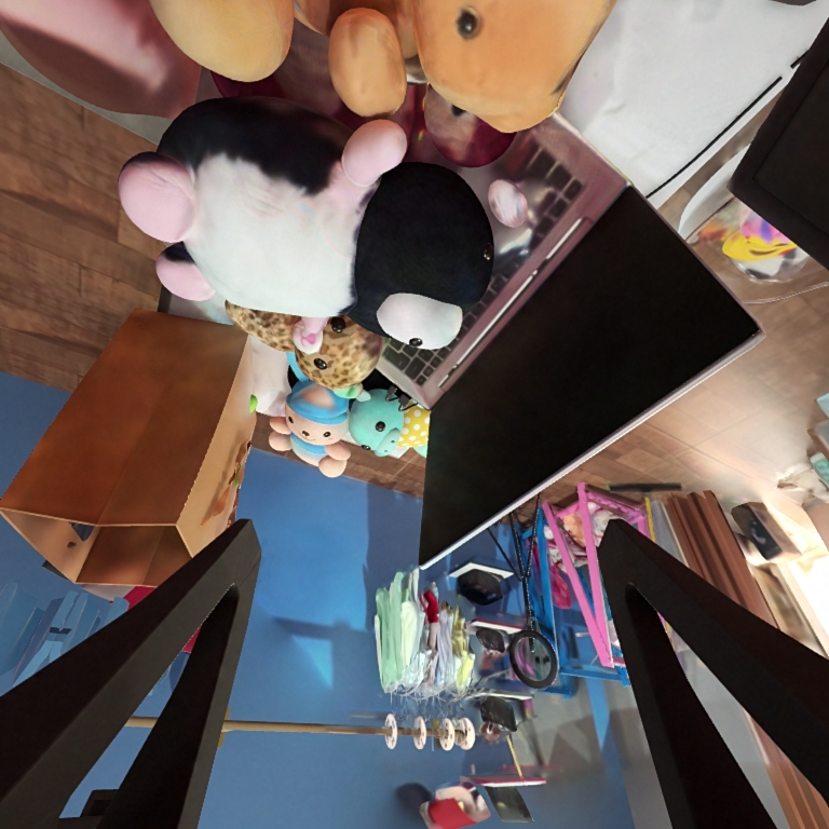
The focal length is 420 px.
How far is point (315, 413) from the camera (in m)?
0.61
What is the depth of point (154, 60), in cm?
43.3
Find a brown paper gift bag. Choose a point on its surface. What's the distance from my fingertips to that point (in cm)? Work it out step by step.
Where the fingertips would meet: pixel (429, 534), depth: about 10.9 cm
Brown paper gift bag: pixel (147, 407), depth: about 50.5 cm
Ahead = object depth - fingertip depth = 50.5 - 10.9 = 39.6 cm
Right of the fingertips: about -32.4 cm
Down from the fingertips: about -3.9 cm
Distance = sqrt(ahead^2 + right^2 + down^2) = sqrt(39.6^2 + (-32.4)^2 + (-3.9)^2) = 51.3 cm
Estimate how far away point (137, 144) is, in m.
1.09
